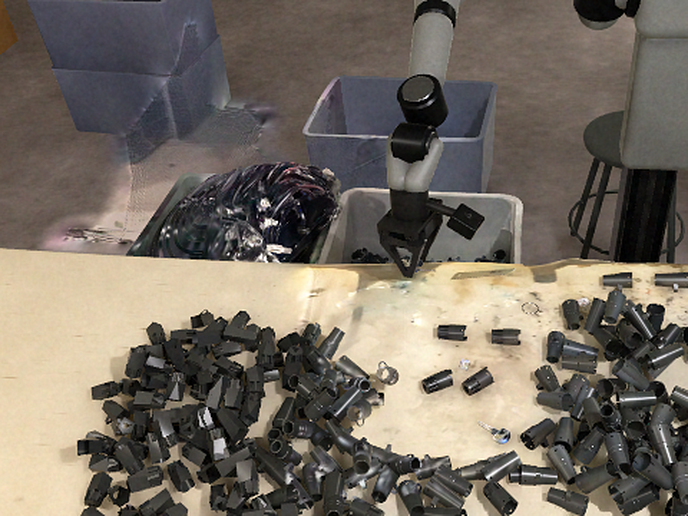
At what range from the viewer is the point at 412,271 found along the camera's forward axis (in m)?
1.16

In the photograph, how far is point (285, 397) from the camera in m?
1.07

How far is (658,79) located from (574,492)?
80.5cm

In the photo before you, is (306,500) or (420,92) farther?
(420,92)

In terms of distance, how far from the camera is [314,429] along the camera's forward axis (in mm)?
1017

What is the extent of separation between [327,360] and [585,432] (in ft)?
1.19

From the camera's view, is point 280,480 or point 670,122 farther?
point 670,122

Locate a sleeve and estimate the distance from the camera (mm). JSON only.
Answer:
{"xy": [556, 457], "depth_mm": 946}

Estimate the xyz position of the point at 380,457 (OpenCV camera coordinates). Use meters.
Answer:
(0.046, 0.253, 0.974)

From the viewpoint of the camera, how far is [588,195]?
2.38m

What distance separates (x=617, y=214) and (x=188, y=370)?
44.00 inches

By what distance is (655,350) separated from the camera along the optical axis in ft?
3.33

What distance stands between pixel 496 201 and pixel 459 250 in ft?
0.54

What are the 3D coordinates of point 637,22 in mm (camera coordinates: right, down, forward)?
(498, -401, 1294)

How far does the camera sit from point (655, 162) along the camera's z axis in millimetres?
1469

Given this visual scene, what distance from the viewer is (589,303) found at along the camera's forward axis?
117.5cm

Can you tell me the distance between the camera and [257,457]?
995 millimetres

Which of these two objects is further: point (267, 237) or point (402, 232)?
point (267, 237)
